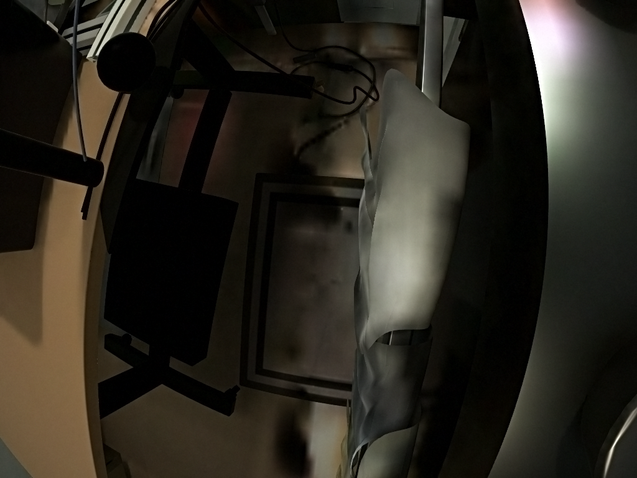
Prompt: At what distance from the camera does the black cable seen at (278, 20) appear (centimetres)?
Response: 75.0

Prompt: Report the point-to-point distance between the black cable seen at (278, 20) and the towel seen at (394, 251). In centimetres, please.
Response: 89.7

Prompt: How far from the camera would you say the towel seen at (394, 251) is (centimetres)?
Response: 16.3

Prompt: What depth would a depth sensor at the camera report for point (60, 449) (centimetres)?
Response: 29.9

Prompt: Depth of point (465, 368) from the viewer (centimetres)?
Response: 18.4

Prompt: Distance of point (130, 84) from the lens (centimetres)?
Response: 22.9

